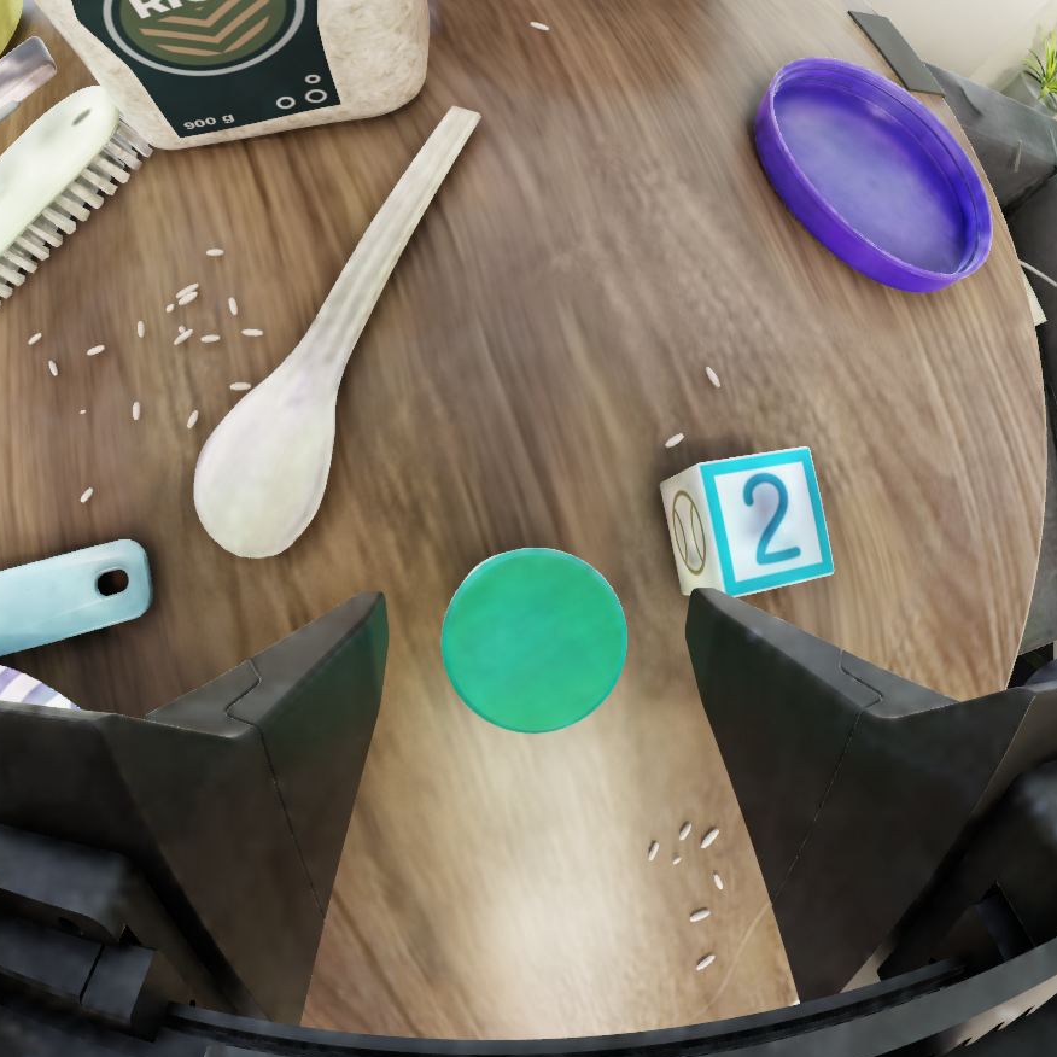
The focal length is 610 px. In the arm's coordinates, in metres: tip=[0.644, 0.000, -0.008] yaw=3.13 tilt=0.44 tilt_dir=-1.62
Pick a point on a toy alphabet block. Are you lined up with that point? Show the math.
Toy alphabet block: pixel (775, 506)
Spot straight below the gripper: (525, 605)
Gap right in the picture ≈ 0.054 m
Gap up in the picture ≈ 0.023 m
Picture right, in the arm's axes = (cos(yaw), sin(yaw)) = (cos(3.13), sin(3.13)) = (-1.000, 0.012)
Picture up, in the arm's axes = (-sin(yaw), cos(yaw)) = (-0.012, -1.000)
Move = gap right × picture right + gap up × picture up = 0.054 × (-1.000, 0.012) + 0.023 × (-0.012, -1.000) = (-0.054, -0.022) m
Goal = tip + move = (0.644, 0.000) + (-0.054, -0.022) = (0.590, -0.022) m
Length of the move = √((-0.054)² + (-0.022)²) = 0.058 m
Lined up (within 0.02 m)? 0.058 ≥ 0.02, so no
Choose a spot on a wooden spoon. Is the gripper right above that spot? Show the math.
Wooden spoon: pixel (251, 490)
Spot straight below the gripper: (525, 605)
Gap right in the picture ≈ -0.071 m
Gap up in the picture ≈ 0.031 m
Picture right, in the arm's axes = (cos(yaw), sin(yaw)) = (cos(3.13), sin(3.13)) = (-1.000, 0.012)
Picture up, in the arm's axes = (-sin(yaw), cos(yaw)) = (-0.012, -1.000)
Move = gap right × picture right + gap up × picture up = -0.071 × (-1.000, 0.012) + 0.031 × (-0.012, -1.000) = (0.071, -0.032) m
Goal = tip + move = (0.644, 0.000) + (0.071, -0.032) = (0.715, -0.032) m
Length of the move = √(0.071² + (-0.032)²) = 0.078 m
Lined up (within 0.02 m)? 0.078 ≥ 0.02, so no
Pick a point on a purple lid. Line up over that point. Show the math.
Purple lid: pixel (831, 176)
Spot straight below the gripper: (525, 605)
Gap right in the picture ≈ 0.107 m
Gap up in the picture ≈ 0.140 m
Picture right, in the arm's axes = (cos(yaw), sin(yaw)) = (cos(3.13), sin(3.13)) = (-1.000, 0.012)
Picture up, in the arm's axes = (-sin(yaw), cos(yaw)) = (-0.012, -1.000)
Move = gap right × picture right + gap up × picture up = 0.107 × (-1.000, 0.012) + 0.140 × (-0.012, -1.000) = (-0.109, -0.139) m
Goal = tip + move = (0.644, 0.000) + (-0.109, -0.139) = (0.535, -0.139) m
Length of the move = √((-0.109)² + (-0.139)²) = 0.177 m
Lined up before moving (within 0.02 m)? 0.177 ≥ 0.02, so no
